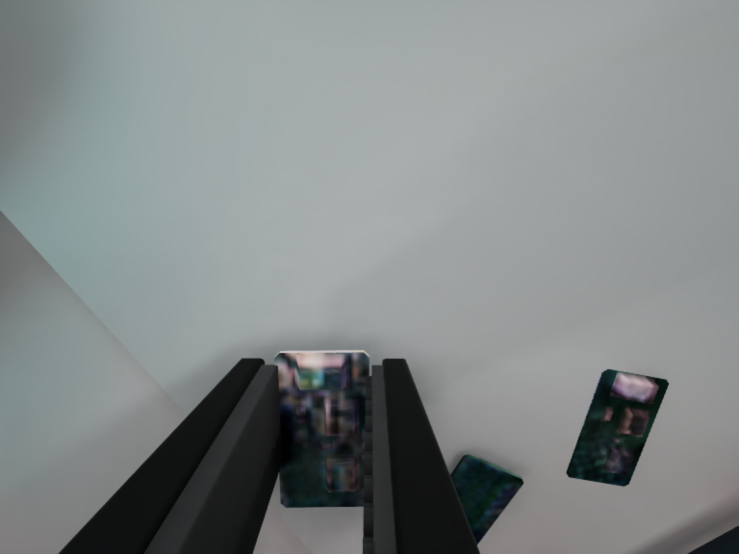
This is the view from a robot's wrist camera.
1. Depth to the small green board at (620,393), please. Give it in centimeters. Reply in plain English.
Depth: 9.2 centimeters.
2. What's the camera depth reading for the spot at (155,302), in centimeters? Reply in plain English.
That's 8.9 centimeters.
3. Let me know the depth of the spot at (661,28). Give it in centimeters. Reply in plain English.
7.6 centimeters from the camera.
